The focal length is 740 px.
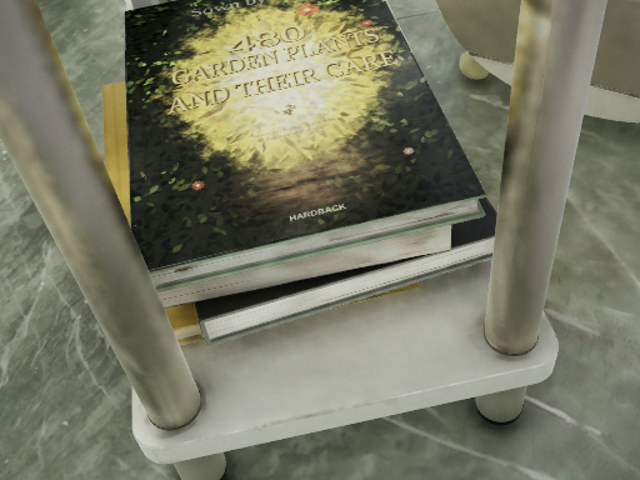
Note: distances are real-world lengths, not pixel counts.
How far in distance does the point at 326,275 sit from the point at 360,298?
0.91 inches

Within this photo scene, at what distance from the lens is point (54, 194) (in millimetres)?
222

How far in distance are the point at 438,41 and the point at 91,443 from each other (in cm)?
42.9

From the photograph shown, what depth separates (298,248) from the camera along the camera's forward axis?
1.030 ft

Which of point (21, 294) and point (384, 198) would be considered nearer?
point (384, 198)

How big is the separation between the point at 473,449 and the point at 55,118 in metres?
0.272

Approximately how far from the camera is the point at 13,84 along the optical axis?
19.4 cm

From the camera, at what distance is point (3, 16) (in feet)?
0.598

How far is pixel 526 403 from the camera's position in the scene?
396 mm

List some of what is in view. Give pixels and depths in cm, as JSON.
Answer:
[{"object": "black book", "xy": [471, 236], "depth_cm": 34.8}]

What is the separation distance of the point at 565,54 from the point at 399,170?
0.114 m

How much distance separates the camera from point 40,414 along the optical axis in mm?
418

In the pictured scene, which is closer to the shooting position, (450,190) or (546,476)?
(450,190)

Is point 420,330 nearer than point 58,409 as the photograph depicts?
Yes

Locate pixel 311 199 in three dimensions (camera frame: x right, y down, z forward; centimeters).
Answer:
(-0.4, -1.8, 31.9)

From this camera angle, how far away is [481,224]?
35.3cm

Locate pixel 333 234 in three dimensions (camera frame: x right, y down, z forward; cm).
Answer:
(0.6, -0.2, 31.2)

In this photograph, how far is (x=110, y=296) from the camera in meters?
0.259
